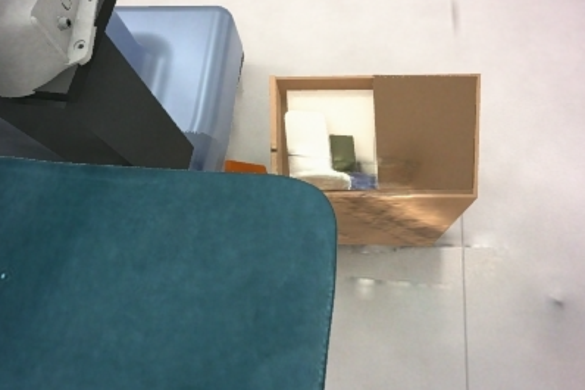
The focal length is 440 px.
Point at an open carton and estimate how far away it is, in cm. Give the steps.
Location: (391, 195)
Edge pixels: (270, 159), (478, 159)
Size in pixels = 478 - 270 = 208 px
Physical size: about 38.9 cm
Distance from the camera = focal length * physical size / size in pixels = 440 * 38.9 / 208 = 82.3 cm
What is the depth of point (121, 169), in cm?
53.7
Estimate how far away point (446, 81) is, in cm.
87.9
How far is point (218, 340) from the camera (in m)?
0.451
